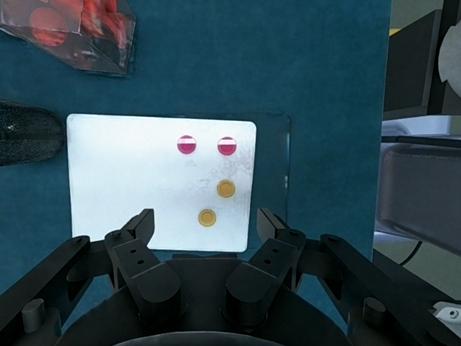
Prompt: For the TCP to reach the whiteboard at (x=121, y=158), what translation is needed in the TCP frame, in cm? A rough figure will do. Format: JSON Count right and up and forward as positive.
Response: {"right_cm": -14, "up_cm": 4, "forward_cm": 14}

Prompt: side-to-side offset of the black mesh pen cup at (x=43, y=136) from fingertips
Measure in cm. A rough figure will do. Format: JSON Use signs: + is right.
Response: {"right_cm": -22}

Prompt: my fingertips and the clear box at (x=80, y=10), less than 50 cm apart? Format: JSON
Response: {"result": true}

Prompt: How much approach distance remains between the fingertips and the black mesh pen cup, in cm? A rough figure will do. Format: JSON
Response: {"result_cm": 9}

